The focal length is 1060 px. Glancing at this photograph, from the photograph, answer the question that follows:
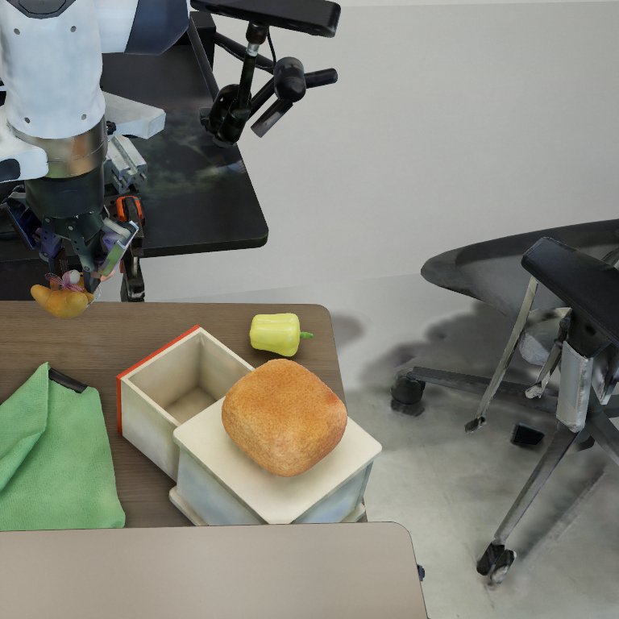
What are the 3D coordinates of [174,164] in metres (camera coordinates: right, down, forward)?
(-0.185, -0.200, 1.447)

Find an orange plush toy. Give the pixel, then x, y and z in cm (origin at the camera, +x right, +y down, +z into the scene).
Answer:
(74,301), at (-23.6, -0.8, 105.8)

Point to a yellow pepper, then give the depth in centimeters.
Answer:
(273, 338), 122.6 centimeters

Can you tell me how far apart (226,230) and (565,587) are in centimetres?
100.5

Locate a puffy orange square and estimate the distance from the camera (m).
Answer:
[271,402], 0.972 m

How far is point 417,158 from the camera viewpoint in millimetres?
2759

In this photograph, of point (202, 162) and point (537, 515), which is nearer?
point (202, 162)

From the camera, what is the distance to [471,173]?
2.75 meters

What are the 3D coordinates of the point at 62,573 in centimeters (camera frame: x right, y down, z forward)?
(-20.5, 21.9, 87.8)

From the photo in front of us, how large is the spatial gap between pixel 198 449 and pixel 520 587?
1.09 metres

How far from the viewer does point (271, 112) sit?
148.3 centimetres

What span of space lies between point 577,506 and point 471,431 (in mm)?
295

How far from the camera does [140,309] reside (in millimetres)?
1271

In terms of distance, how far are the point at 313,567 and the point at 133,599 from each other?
15.6cm

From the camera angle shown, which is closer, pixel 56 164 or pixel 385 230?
pixel 56 164

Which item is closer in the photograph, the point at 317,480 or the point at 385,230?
the point at 317,480

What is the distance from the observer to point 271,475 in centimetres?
99.6

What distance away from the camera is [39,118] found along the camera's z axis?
2.939 feet

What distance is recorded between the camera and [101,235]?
4.360 feet

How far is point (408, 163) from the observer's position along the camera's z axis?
2.74 meters
